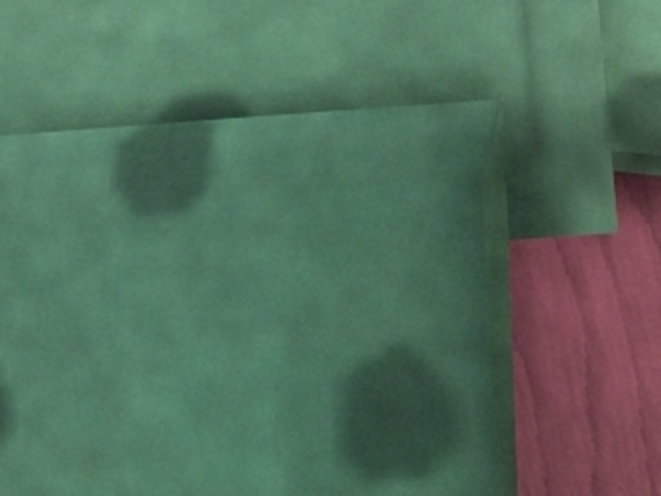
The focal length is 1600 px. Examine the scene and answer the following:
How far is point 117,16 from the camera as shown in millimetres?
129

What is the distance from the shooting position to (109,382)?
118mm

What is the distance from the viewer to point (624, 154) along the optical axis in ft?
0.424

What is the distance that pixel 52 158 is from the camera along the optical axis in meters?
0.124

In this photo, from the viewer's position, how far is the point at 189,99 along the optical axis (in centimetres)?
12.7

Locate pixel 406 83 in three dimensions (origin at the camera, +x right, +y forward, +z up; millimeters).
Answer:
(6, 125, 13)

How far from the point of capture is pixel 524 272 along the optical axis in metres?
0.157

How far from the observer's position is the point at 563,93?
0.125m

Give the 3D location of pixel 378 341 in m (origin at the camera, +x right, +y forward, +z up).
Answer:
(0.003, 0.108, -0.006)

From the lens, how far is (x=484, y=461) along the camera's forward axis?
0.337 ft

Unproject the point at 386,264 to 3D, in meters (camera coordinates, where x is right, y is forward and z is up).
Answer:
(0.004, 0.109, -0.001)

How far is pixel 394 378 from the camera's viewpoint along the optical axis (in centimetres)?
10.6
